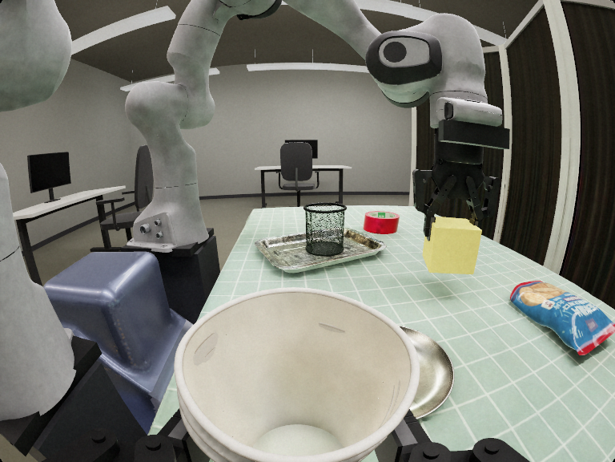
What is the direct line distance between the silver tray near (287, 246) and the surface at (70, 291)? In mm, please. Number only.
459
how far away is the silver tray near (287, 246) from the camera in this shot
In mm, please. Number only.
596
Can you tell how far the black mesh pen holder near (337, 251) is from the camera? In mm, please. Number only.
552
What is the distance between the camera and the surface at (572, 256)? In mm, please. Number only.
473
What's the depth to the yellow cube near (456, 241)? In mm, please. Number only.
329
